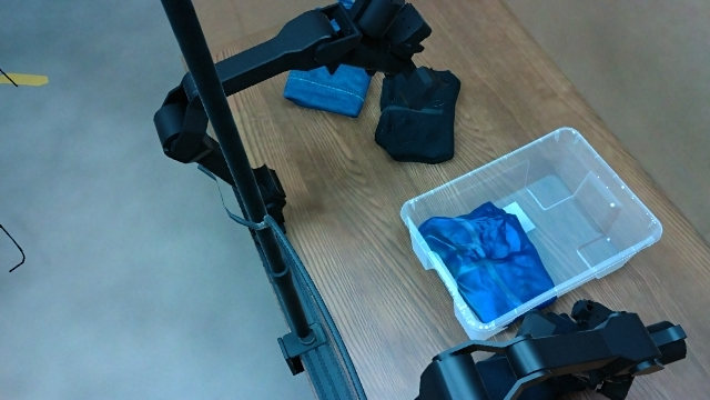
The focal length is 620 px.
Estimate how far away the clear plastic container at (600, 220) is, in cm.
115.2
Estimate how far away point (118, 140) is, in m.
2.400
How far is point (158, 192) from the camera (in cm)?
226.3
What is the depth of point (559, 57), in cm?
143.9
